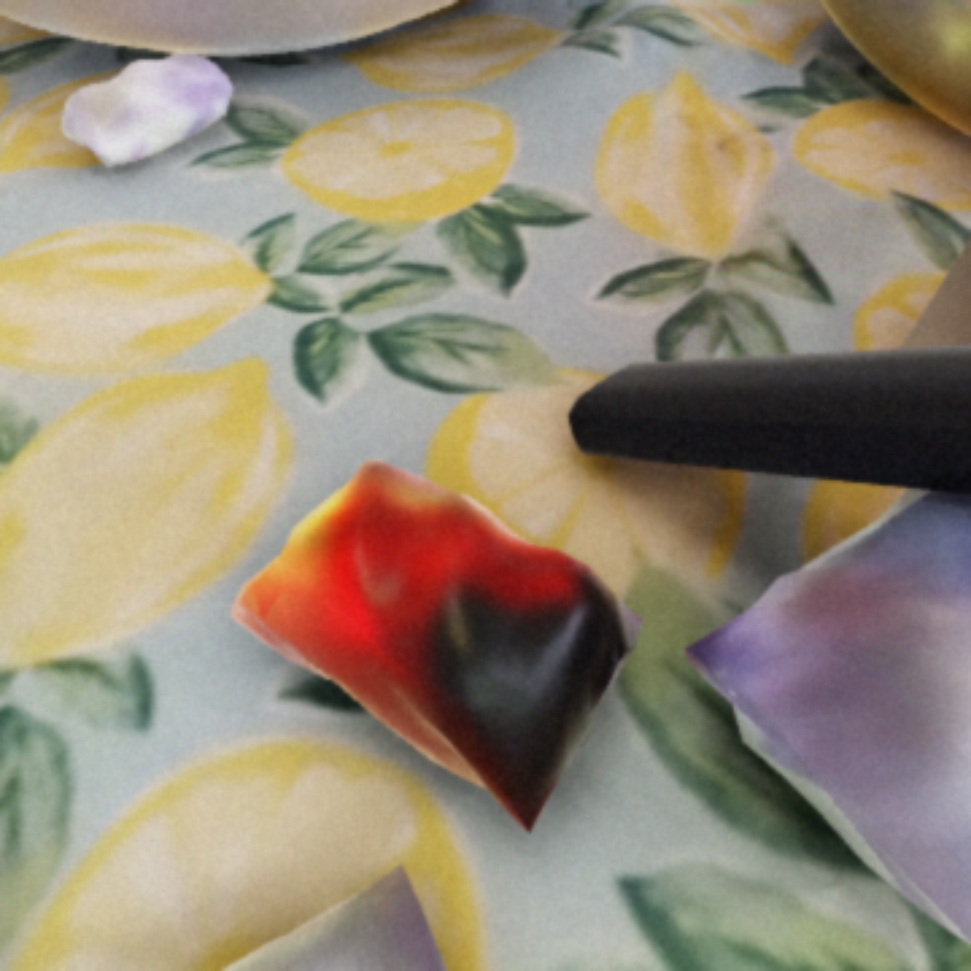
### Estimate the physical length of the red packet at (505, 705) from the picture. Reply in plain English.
The length of the red packet at (505, 705) is about 55 mm.

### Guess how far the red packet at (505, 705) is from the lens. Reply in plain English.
From the lens, the red packet at (505, 705) is about 101 mm away.

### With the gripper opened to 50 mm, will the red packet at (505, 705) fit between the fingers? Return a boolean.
True

